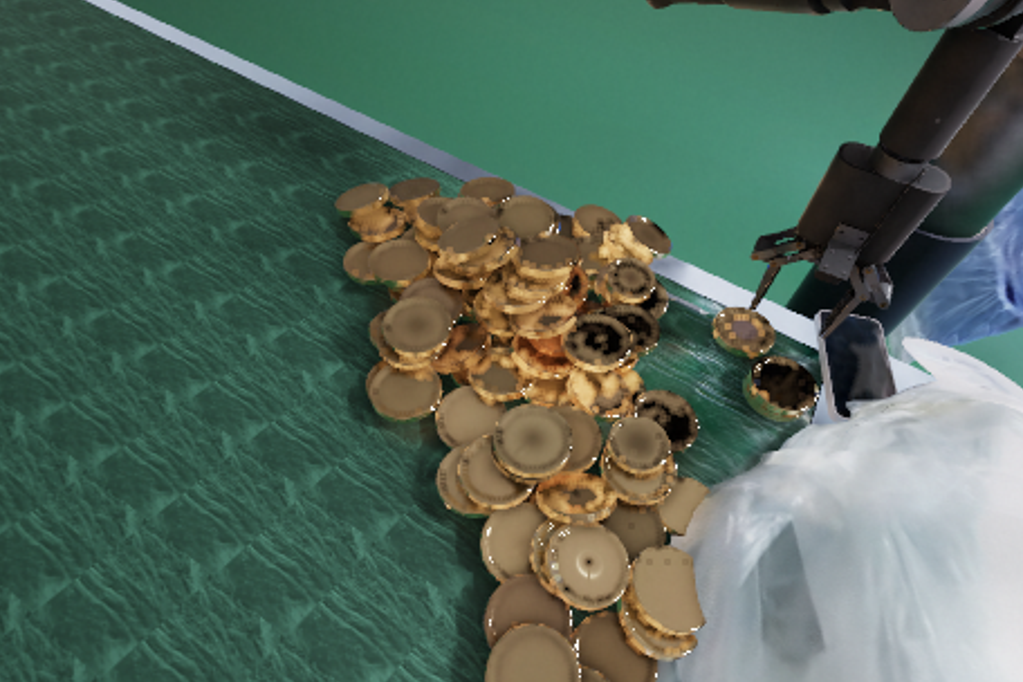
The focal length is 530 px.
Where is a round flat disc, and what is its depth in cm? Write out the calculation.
Position in the image: (644, 443)
Endpoints: (608, 444), (670, 444)
Span in the image = 670 − 608 = 62 px
Physical span ≈ 6.1 cm
Distance = focal length × physical span / span in the image = 530 × 6.1 / 62 = 52.1 cm
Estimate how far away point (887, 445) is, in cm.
49.4
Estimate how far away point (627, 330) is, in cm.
56.2
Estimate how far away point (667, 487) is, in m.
0.505
